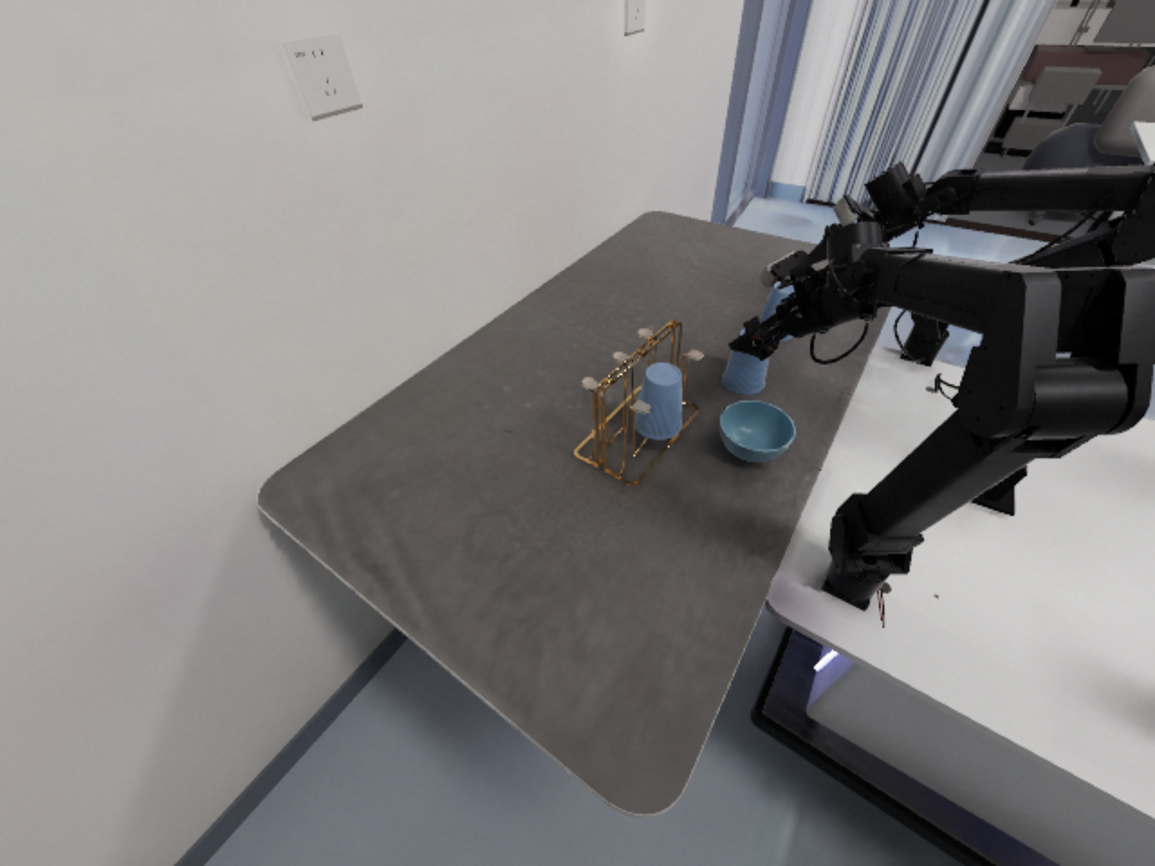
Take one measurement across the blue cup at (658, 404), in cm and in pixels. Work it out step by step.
Actual size ≈ 12.7 cm
Edge pixels: (658, 363), (658, 439)
Size in pixels = 439 - 363 = 76 px
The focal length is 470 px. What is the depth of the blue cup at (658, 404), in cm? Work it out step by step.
Distance = focal length * actual size / size in pixels = 470 * 12.7 / 76 = 78.5 cm
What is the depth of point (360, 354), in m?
0.874
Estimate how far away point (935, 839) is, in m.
0.941
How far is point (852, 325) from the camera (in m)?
1.057
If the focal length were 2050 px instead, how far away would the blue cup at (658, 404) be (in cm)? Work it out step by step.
Distance = focal length * actual size / size in pixels = 2050 * 12.7 / 76 = 342.6 cm
